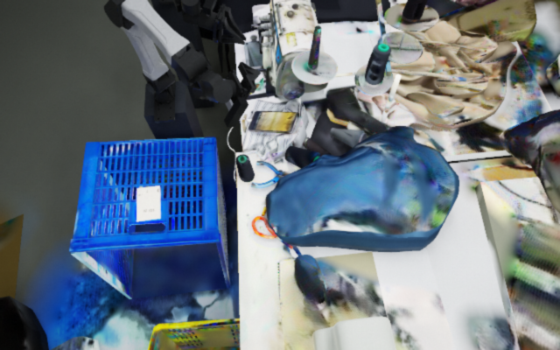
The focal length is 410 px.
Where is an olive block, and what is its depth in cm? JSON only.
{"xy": [485, 19], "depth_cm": 151.6}
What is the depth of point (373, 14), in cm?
158.0
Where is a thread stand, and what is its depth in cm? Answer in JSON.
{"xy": [406, 48], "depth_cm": 121.1}
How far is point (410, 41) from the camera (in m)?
1.22
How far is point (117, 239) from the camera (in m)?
1.26
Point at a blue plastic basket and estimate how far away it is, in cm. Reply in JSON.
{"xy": [186, 266], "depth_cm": 190.3}
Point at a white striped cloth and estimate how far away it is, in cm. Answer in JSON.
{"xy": [257, 143], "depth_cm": 133.0}
